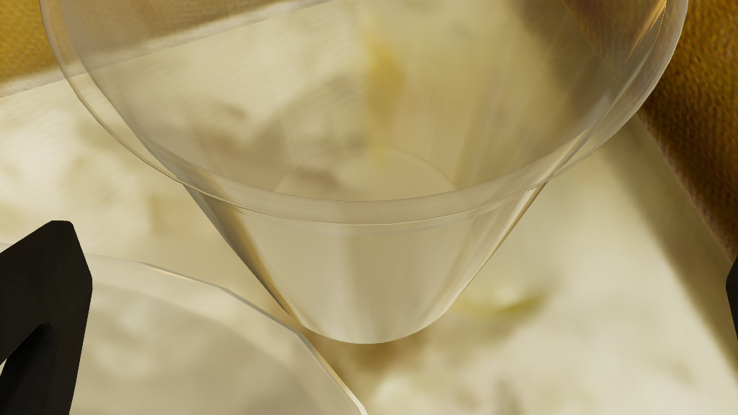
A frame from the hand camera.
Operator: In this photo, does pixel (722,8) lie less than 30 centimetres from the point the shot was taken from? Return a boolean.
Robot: true
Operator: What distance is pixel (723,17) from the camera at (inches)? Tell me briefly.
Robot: Looking through the camera, pixel (723,17) is about 7.3 inches away.
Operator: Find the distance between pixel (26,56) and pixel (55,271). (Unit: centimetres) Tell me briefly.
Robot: The Euclidean distance from pixel (26,56) to pixel (55,271) measures 15.3 centimetres.
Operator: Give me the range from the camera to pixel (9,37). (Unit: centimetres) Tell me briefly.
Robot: From where the picture was taken, pixel (9,37) is about 22.1 centimetres away.
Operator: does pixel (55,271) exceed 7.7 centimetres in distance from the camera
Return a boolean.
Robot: true
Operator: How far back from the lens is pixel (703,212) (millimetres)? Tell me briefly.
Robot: Pixel (703,212) sits 221 millimetres from the camera.
